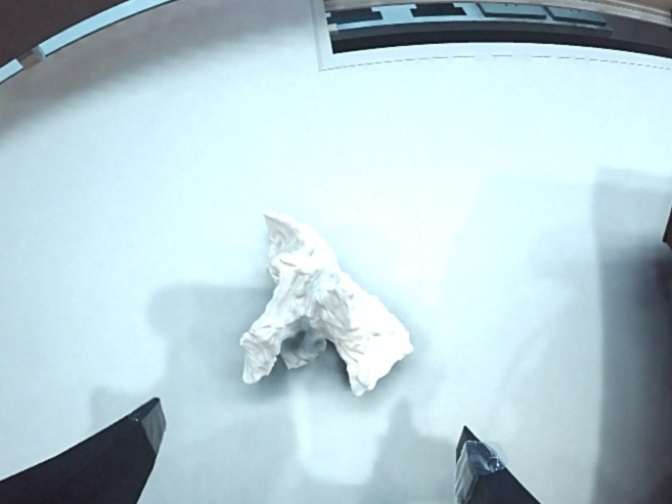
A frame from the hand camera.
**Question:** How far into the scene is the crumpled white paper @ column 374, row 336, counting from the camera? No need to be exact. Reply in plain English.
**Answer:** The camera sees the crumpled white paper @ column 374, row 336 at a depth of 13 cm.

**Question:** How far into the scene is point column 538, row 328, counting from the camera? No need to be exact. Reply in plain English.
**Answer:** The camera sees point column 538, row 328 at a depth of 15 cm.

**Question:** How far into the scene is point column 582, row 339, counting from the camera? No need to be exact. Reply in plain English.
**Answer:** The camera sees point column 582, row 339 at a depth of 15 cm.

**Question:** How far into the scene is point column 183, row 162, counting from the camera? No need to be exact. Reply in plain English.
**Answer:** The camera sees point column 183, row 162 at a depth of 21 cm.

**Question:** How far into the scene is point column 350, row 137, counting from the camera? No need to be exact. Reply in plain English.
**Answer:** The camera sees point column 350, row 137 at a depth of 20 cm.

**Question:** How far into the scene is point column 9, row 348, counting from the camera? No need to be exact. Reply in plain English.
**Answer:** The camera sees point column 9, row 348 at a depth of 17 cm.

